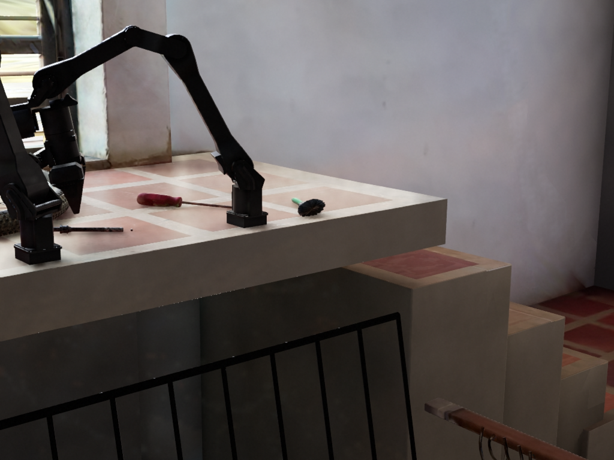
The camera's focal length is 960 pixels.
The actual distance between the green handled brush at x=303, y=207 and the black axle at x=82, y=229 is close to 0.5 metres.
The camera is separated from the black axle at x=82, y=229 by 1.9 metres.
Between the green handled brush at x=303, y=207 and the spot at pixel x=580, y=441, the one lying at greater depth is the spot at pixel x=580, y=441.
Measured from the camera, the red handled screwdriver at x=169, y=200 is 2.2 metres away.
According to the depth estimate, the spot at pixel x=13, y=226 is 1.9 metres from the camera.
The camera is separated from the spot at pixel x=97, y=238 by 1.9 metres.
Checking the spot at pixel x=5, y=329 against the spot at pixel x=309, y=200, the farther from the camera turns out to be the spot at pixel x=309, y=200.
